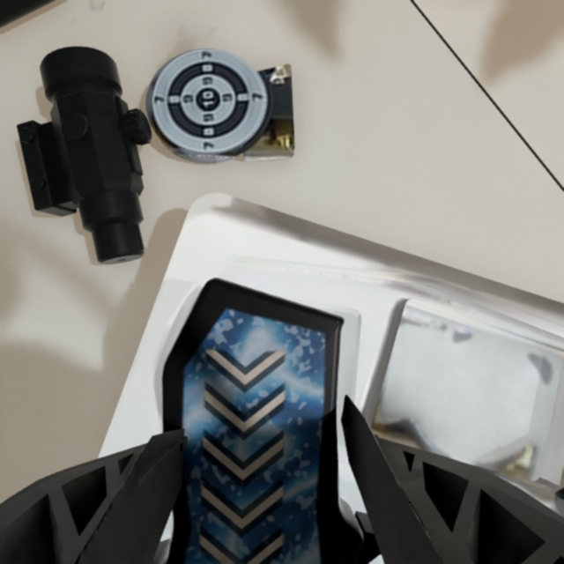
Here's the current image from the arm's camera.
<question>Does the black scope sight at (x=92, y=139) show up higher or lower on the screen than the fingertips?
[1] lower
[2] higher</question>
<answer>[2]</answer>
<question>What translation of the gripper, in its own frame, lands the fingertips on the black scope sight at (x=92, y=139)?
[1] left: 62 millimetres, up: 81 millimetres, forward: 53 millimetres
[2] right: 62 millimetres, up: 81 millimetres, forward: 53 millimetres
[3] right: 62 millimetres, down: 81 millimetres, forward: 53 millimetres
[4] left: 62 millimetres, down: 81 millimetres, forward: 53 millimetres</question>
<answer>[1]</answer>
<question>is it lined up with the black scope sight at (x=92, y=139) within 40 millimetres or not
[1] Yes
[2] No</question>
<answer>[2]</answer>
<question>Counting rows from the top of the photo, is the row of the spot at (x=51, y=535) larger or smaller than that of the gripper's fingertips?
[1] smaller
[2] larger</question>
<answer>[2]</answer>
